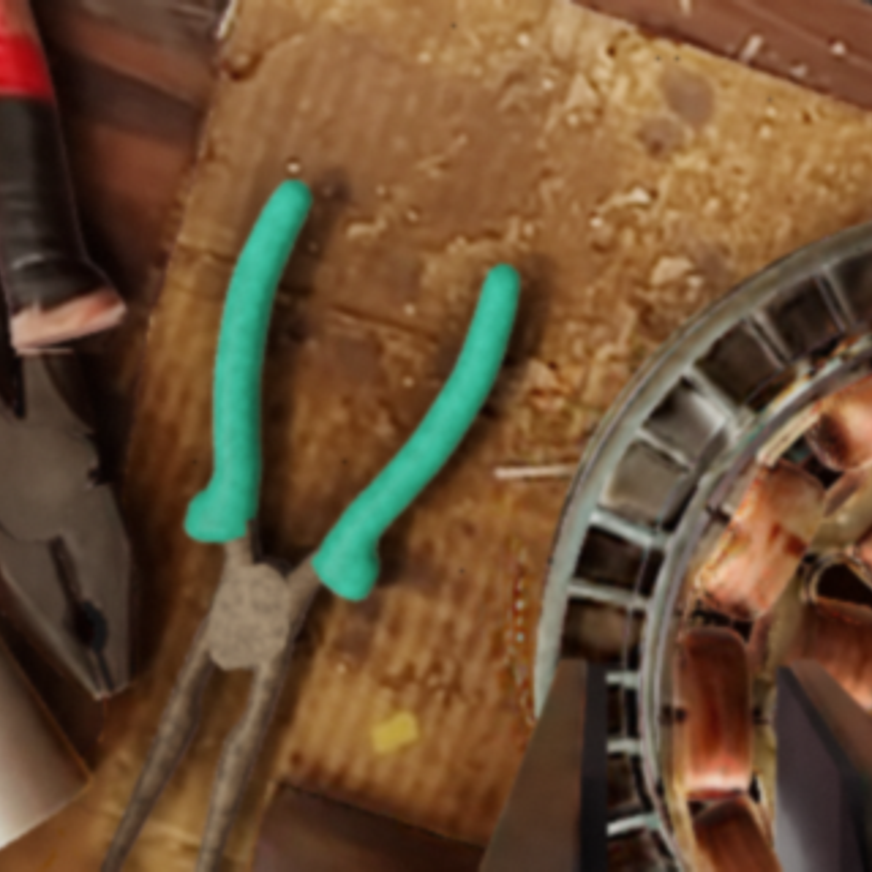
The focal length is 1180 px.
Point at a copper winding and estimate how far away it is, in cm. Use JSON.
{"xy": [707, 709], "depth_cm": 19.0}
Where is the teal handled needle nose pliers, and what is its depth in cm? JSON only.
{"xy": [241, 609], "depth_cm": 25.4}
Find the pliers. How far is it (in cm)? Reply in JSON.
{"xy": [47, 276], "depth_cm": 24.6}
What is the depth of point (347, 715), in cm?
26.5
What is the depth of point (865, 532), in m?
0.197
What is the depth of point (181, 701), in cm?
25.7
